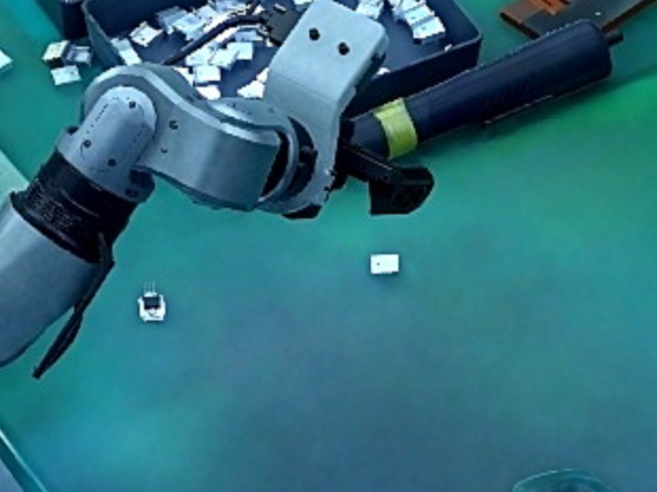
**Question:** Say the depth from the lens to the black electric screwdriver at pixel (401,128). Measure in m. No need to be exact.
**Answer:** The depth is 2.8 m.

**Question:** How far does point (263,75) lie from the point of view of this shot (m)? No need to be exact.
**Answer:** About 2.9 m from the camera.

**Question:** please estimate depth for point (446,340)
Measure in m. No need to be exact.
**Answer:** Point (446,340) sits about 2.7 m away.

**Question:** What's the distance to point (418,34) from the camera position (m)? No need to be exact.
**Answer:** About 2.9 m.

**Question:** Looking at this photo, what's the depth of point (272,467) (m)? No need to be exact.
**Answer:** 2.6 m, roughly.

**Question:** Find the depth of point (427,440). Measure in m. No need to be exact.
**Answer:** It's 2.6 m away.

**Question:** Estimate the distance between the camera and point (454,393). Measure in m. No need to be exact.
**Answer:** Maybe 2.7 m.

